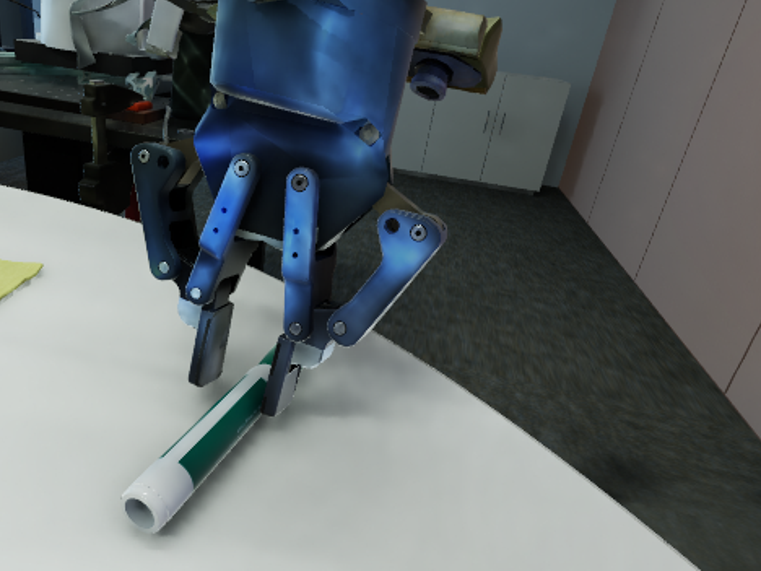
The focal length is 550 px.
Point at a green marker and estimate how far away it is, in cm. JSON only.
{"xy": [148, 513], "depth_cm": 19.4}
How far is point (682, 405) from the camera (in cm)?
163.2
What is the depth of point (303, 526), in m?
0.20
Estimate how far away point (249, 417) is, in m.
0.23
